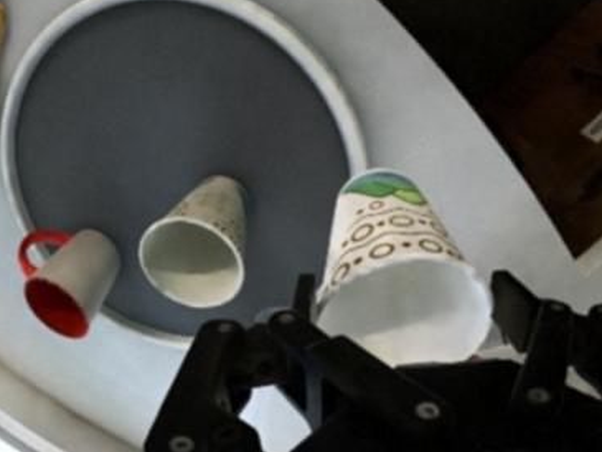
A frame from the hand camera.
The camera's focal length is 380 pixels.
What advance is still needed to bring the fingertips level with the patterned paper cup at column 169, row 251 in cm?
15.1 cm
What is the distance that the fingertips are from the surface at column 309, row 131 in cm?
21.7 cm
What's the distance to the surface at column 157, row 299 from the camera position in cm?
45.0 cm
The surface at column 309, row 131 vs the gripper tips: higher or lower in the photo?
higher
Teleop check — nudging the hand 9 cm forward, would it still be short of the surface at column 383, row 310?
nope
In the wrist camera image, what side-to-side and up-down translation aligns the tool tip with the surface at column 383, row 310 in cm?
left: 0.1 cm, down: 3.8 cm
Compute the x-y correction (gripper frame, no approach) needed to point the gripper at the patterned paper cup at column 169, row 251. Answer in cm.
left: 18.1 cm, down: 3.7 cm
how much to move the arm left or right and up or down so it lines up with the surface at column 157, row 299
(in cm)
left: 26.2 cm, down: 14.2 cm
